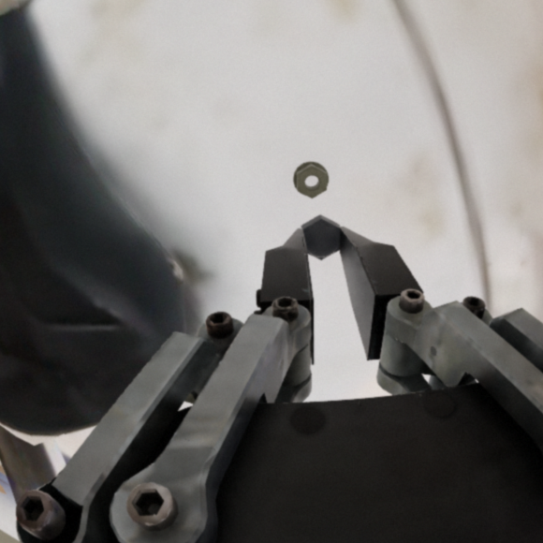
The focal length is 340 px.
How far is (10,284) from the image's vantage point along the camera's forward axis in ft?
0.41

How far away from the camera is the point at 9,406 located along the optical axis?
0.12 m

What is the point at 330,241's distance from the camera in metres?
0.12

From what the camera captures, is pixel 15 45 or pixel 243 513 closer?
pixel 243 513

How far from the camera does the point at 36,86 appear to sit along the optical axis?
129mm

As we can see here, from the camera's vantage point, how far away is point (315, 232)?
0.12 meters

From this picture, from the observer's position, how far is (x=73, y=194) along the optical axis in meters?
0.14

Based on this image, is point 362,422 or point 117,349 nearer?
point 362,422

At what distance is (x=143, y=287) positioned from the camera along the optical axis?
0.16 metres

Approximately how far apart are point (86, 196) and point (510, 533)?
182 millimetres

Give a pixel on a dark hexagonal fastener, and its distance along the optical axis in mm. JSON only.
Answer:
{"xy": [320, 237], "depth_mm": 121}

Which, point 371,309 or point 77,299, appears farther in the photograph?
point 77,299

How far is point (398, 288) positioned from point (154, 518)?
6.7 cm

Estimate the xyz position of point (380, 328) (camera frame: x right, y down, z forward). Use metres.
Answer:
(0.026, 0.014, 0.078)

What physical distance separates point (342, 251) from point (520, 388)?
0.292 feet

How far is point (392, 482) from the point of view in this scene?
3.4cm

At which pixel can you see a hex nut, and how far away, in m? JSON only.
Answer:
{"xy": [303, 173], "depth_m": 0.151}

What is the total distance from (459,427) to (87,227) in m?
0.16

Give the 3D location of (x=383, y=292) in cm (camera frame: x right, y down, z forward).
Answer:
(2.5, 0.5, 7.4)
